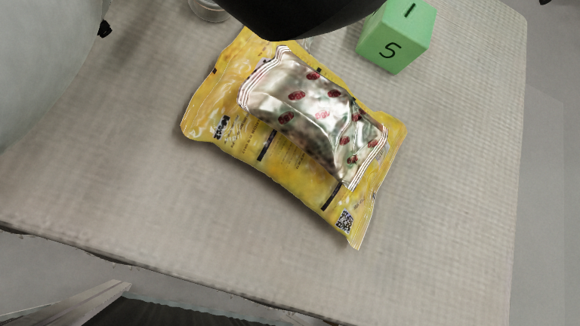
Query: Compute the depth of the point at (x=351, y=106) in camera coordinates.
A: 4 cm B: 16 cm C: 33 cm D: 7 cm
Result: C
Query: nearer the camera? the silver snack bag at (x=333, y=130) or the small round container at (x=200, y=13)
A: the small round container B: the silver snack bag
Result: B
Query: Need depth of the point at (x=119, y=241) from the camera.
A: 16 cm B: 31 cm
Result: B
